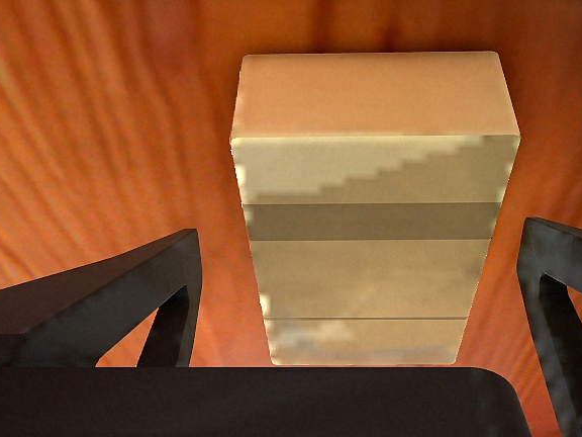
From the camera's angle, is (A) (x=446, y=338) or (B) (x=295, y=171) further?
(A) (x=446, y=338)

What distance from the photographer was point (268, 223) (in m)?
0.129

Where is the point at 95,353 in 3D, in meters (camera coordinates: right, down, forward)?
(-0.026, 0.018, 0.086)

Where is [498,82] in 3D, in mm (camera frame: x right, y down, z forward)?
(39, -26, 116)

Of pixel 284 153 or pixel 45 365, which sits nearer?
pixel 45 365

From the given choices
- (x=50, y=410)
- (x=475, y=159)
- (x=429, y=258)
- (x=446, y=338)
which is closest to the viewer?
(x=50, y=410)

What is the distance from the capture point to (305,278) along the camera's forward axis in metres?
0.144

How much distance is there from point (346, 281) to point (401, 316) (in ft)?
0.068

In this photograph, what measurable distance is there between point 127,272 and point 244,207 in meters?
0.034

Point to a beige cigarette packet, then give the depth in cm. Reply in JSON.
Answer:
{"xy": [333, 238], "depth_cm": 13.2}

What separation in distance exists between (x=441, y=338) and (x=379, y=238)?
4.7 centimetres

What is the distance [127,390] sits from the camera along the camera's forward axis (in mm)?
61

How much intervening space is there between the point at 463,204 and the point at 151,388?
7.9 cm

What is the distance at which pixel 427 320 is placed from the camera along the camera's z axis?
0.512 feet

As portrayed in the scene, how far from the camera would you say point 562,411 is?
117 mm

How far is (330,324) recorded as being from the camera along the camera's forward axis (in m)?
0.159

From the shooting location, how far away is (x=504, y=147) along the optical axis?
110mm

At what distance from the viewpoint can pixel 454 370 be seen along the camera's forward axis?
61 millimetres
